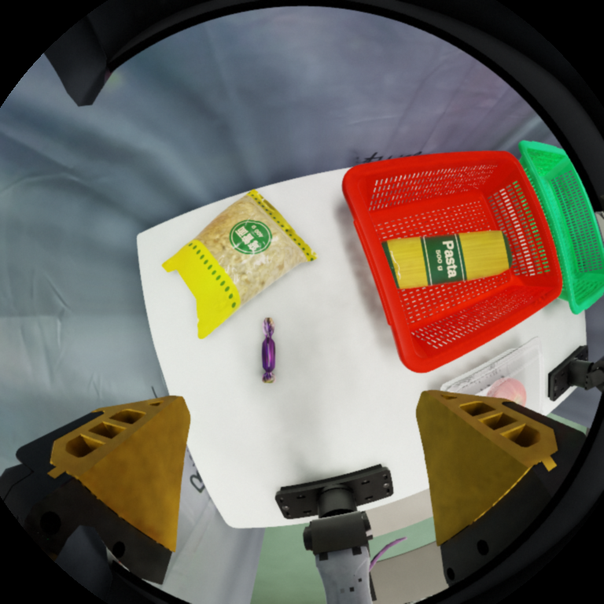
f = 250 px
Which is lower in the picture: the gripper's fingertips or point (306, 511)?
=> point (306, 511)
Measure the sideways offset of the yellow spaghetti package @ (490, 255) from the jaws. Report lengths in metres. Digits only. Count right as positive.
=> 0.316
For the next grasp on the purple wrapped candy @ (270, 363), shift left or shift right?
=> left
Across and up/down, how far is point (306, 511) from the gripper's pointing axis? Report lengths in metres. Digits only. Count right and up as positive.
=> [0.008, -0.393]
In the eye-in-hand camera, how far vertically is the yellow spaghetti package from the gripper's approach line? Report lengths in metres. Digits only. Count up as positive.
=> 0.022
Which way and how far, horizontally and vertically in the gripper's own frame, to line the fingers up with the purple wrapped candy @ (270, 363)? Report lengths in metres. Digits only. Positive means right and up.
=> [-0.044, -0.138]
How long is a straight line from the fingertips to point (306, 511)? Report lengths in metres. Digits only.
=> 0.404
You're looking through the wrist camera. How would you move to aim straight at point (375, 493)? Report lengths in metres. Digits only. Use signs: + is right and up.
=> [0.126, -0.353]
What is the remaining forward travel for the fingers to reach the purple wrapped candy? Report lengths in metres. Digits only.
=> 0.218
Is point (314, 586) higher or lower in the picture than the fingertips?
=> lower
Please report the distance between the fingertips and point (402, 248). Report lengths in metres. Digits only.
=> 0.303
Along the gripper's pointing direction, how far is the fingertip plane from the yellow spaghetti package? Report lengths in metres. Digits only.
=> 0.260
